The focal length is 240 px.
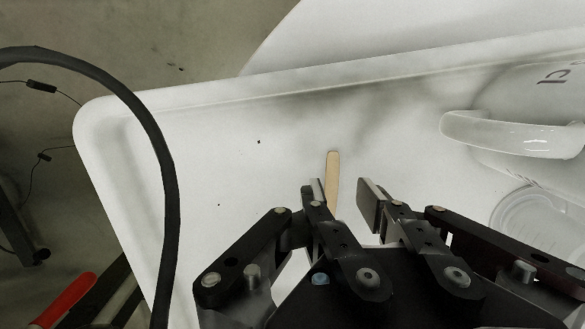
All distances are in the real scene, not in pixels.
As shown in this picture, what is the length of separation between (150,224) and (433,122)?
24.9 centimetres

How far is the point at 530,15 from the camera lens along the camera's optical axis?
6.76 inches

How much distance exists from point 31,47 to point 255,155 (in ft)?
0.436

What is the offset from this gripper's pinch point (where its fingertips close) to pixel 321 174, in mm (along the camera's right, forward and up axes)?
(-8, 31, 11)

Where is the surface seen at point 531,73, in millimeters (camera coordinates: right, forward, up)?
(151, 154, 58)

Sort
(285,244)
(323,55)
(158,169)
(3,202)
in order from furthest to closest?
1. (3,202)
2. (158,169)
3. (323,55)
4. (285,244)

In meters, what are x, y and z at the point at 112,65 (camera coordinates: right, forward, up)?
(-0.627, 0.845, 0.343)

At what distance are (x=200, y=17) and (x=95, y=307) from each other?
0.823 meters

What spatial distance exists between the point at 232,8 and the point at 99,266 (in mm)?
1247

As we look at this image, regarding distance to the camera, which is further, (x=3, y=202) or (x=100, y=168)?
(x=3, y=202)

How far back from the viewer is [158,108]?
160 mm

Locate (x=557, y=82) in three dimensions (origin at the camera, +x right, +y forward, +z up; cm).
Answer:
(14.5, 13.3, 4.5)

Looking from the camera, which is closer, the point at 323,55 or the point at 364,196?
the point at 364,196

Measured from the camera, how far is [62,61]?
0.083m

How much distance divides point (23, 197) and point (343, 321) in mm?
1468

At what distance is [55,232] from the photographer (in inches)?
41.69

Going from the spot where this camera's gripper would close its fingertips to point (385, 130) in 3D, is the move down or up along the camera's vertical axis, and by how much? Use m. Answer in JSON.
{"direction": "up", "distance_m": 0.046}

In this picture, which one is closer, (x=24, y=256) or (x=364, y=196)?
(x=364, y=196)

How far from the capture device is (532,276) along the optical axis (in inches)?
3.28

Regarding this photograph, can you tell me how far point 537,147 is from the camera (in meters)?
0.113

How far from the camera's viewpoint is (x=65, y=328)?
357 mm

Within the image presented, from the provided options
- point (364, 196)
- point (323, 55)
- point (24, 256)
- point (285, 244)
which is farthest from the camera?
point (24, 256)

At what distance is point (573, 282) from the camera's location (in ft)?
0.252

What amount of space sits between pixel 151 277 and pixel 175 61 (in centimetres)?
83.3

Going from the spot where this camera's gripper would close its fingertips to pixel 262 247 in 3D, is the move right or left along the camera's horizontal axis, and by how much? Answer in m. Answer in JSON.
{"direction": "left", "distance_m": 0.043}

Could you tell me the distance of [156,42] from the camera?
82.3cm

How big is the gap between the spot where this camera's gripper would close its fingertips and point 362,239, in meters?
0.080
